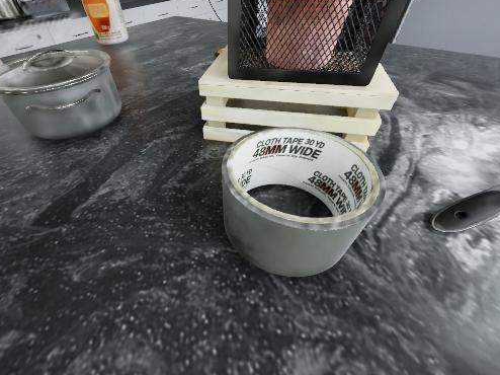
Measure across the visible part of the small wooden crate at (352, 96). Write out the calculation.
True size ≈ 15.0 cm
Opposite edges: (199, 90), (379, 110)
Size in pixels = √((379 - 199)² + (110 - 90)²) = 181 px
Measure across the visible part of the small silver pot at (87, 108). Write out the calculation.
True size ≈ 5.2 cm
Opposite edges: (53, 87), (64, 138)
Size in pixels = √((64 - 53)² + (138 - 87)²) = 52 px
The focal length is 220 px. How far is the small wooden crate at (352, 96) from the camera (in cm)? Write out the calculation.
Depth = focal length × true size / size in pixels = 220 × 15.0 / 181 = 18.2 cm
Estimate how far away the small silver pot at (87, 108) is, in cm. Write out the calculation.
Depth = focal length × true size / size in pixels = 220 × 5.2 / 52 = 22.0 cm
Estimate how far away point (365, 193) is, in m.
0.119
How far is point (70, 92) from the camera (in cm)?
21.4
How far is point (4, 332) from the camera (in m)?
0.120
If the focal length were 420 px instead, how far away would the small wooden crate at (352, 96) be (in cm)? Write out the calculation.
Depth = focal length × true size / size in pixels = 420 × 15.0 / 181 = 34.8 cm
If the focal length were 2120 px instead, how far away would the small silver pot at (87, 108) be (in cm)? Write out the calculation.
Depth = focal length × true size / size in pixels = 2120 × 5.2 / 52 = 212.0 cm
